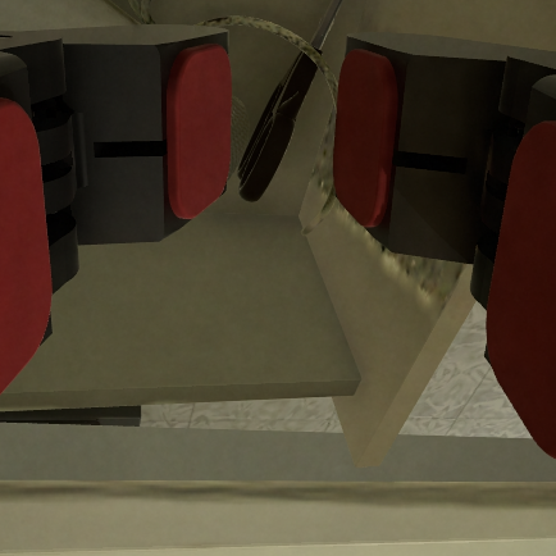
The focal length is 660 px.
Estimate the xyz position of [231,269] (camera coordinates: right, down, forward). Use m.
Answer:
(-0.027, -0.005, 0.384)

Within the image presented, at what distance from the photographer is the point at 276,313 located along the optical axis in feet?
1.202

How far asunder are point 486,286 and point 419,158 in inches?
1.20

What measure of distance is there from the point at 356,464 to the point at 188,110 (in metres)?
0.271

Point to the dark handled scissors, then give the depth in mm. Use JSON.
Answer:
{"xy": [283, 118], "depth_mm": 314}

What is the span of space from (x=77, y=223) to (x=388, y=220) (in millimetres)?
60

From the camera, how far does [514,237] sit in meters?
0.081

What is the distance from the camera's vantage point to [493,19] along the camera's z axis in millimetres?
244

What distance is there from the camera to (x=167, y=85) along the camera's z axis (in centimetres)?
11.9

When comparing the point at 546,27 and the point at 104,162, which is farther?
the point at 546,27

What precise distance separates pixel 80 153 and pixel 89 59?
0.055ft

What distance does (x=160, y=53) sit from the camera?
0.115 m

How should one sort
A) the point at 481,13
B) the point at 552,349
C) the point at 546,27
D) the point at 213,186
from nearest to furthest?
the point at 552,349, the point at 213,186, the point at 546,27, the point at 481,13

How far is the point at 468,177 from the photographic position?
12.0cm

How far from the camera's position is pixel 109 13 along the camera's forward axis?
273mm

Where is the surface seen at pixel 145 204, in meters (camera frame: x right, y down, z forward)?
(-0.026, -0.014, 0.126)

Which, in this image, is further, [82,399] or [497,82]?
[82,399]

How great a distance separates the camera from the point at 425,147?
120 millimetres
